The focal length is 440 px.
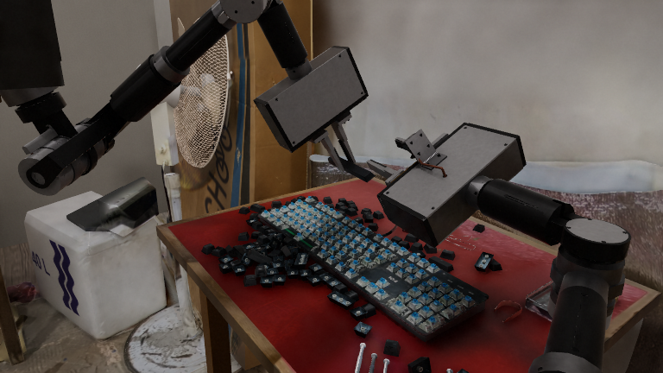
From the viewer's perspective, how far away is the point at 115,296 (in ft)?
5.414

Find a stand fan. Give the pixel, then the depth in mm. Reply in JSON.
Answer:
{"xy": [167, 135], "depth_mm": 1382}

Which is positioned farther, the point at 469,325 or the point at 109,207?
the point at 109,207

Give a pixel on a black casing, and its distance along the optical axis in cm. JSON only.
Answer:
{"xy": [142, 198], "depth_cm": 164.1}

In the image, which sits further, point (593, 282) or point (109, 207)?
point (109, 207)

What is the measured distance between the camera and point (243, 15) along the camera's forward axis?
1.693ft

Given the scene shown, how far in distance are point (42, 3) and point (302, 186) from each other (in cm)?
120.2

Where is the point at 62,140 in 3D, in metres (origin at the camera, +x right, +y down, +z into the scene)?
(-0.378, -0.065, 0.622)

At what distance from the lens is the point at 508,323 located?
0.575m

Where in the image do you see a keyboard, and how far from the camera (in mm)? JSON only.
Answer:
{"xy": [422, 305], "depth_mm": 578}

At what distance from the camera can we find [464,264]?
2.350 ft

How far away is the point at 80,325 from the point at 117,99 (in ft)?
4.738

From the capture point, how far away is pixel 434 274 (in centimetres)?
64.6

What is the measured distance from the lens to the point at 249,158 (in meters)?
1.273

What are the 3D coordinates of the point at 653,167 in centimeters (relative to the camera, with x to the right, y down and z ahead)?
(47.1, -2.7, 65.0)

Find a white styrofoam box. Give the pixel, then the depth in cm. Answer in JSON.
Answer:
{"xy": [126, 286], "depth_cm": 168.2}

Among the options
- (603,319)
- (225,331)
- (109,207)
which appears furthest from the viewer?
(109,207)

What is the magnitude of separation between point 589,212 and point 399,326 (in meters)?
0.401

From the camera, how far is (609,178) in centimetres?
70.5

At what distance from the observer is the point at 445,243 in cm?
78.4

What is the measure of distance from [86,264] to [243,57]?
3.069 ft
